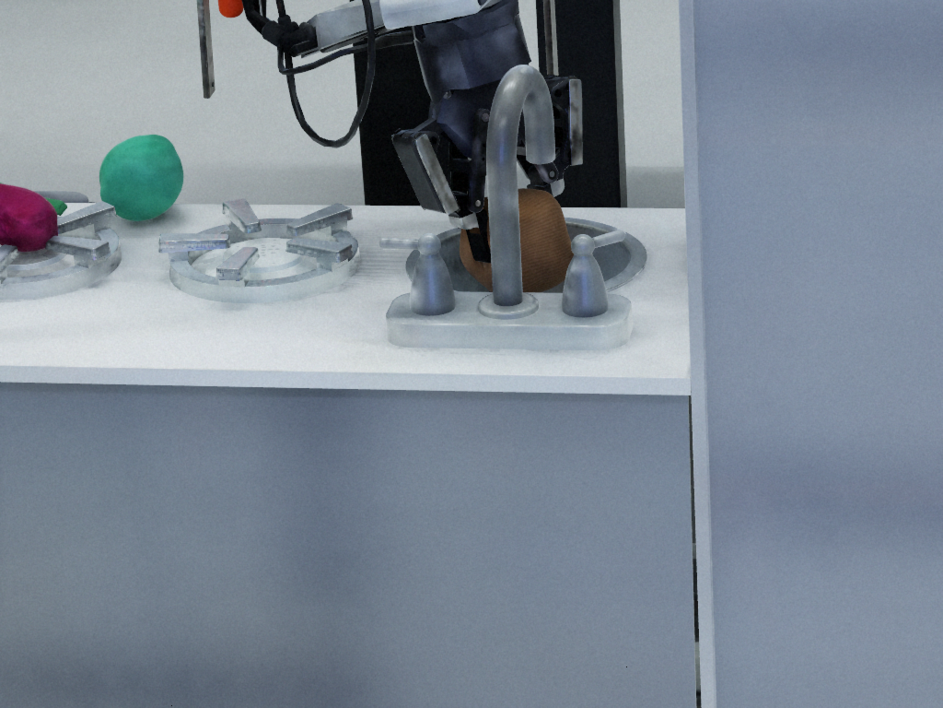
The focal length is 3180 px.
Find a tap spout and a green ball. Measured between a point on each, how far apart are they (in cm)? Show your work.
Tap spout: at (532, 99), depth ~ 206.6 cm
Green ball: at (133, 186), depth ~ 225.9 cm
Offset across the image ~ 28.4 cm
Depth offset = 225.9 - 206.6 = 19.3 cm
Total distance = sqrt(offset across the image**2 + depth offset**2) = sqrt(28.4**2 + 19.3**2) = 34.3 cm
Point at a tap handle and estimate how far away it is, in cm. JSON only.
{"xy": [588, 289], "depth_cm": 203.2}
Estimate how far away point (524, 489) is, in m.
2.038
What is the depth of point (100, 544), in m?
2.106
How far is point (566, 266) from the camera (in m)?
2.168
